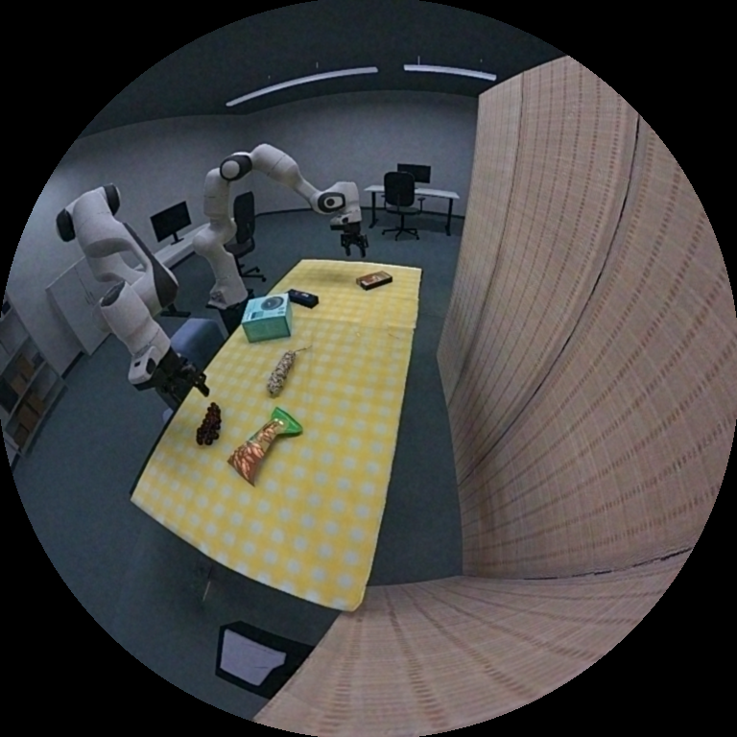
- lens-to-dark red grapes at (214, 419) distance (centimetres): 60.8
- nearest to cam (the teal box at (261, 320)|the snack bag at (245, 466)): snack bag
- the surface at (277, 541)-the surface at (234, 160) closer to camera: surface at (277, 541)
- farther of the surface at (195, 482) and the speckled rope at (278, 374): speckled rope at (278, 374)
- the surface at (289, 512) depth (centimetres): 48.7
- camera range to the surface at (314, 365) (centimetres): 79.5
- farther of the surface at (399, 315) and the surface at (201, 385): surface at (399, 315)
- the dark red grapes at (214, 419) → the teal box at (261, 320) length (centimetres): 37.3
